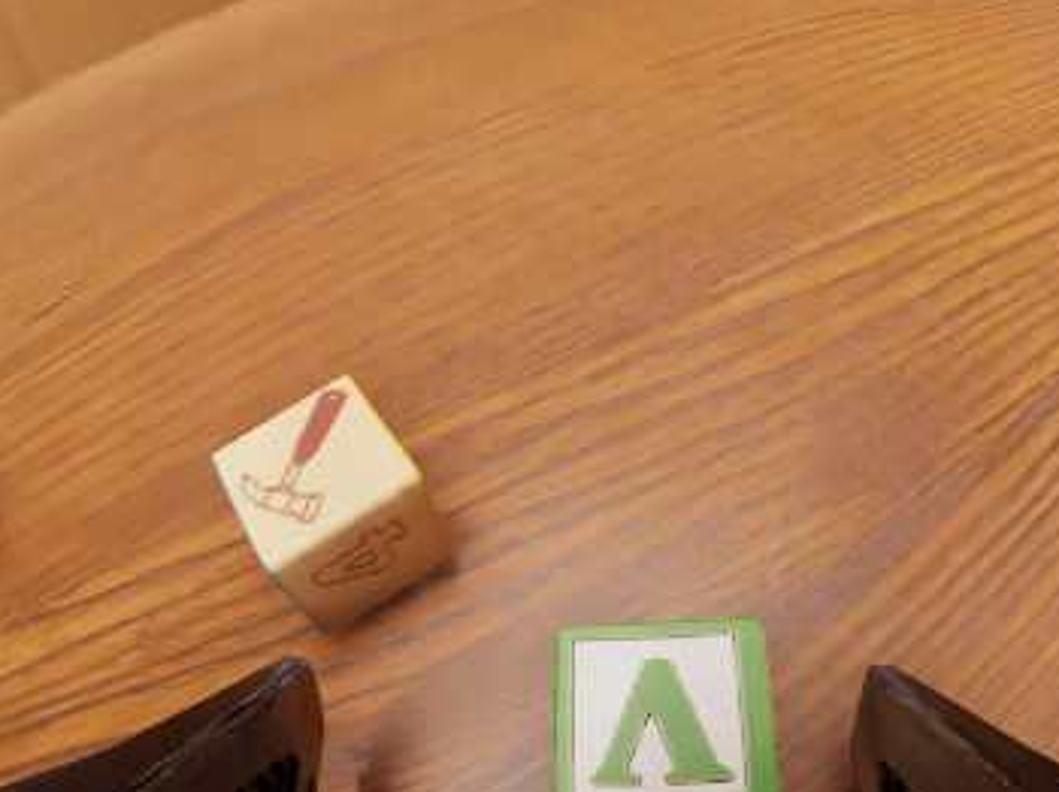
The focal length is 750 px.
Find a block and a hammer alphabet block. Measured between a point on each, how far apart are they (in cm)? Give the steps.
Block: at (655, 717), depth ≈ 9.0 cm
Hammer alphabet block: at (334, 464), depth ≈ 12.1 cm
Gap in the image plane ≈ 5.9 cm
Depth gap = 12.1 - 9.0 = 3.1 cm
Straight-line distance = sqrt(gap in the image plane^2 + depth gap^2) = sqrt(5.9^2 + 3.1^2) = 6.7 cm
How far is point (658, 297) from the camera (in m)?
0.184
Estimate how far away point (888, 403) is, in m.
0.157
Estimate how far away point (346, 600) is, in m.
0.126
